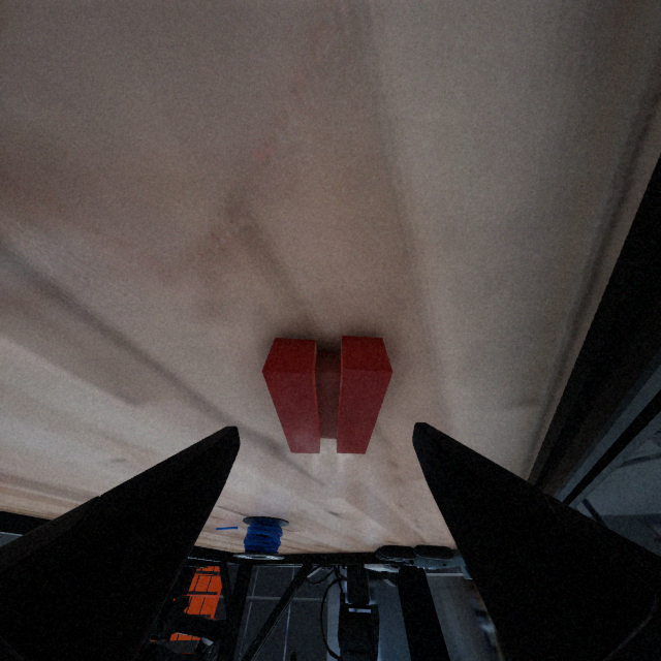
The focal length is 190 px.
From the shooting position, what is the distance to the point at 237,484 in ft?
0.651

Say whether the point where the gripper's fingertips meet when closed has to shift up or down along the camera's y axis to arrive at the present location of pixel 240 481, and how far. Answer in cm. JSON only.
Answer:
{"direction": "down", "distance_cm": 11.1}

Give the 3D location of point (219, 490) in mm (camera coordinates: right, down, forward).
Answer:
(-36, 52, 64)

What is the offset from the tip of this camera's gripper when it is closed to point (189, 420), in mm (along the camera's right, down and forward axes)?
(-87, 18, 46)

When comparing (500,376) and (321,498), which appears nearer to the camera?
(500,376)

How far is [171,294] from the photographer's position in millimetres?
70

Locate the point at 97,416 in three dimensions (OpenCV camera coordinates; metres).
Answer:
(-0.147, 0.054, 0.123)

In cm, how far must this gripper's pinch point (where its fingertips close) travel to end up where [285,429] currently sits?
2.3

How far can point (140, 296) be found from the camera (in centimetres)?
7.1

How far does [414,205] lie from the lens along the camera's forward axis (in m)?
0.052

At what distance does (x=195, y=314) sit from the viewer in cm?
7.5

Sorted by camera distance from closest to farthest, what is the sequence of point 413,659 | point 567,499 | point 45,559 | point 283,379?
1. point 45,559
2. point 283,379
3. point 567,499
4. point 413,659

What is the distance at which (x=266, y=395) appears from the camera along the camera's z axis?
10.5 cm

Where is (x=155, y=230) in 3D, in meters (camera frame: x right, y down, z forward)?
(-0.052, -0.029, 0.057)

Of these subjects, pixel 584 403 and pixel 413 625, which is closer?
pixel 584 403

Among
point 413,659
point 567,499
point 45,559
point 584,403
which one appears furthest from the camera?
point 413,659

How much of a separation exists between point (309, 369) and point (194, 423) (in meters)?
0.110

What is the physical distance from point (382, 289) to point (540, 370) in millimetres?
88

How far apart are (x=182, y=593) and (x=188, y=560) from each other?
0.237 ft

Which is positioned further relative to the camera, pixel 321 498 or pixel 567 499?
pixel 321 498

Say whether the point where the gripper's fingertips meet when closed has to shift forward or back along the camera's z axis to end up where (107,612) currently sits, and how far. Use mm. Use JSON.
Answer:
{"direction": "back", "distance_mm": 43}

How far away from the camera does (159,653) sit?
0.549m

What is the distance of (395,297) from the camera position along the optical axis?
0.069 metres

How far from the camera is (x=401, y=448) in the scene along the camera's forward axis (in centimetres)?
14.1

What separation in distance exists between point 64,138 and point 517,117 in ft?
0.340

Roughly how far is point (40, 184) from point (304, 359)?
0.085 metres

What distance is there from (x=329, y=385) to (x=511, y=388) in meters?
0.093
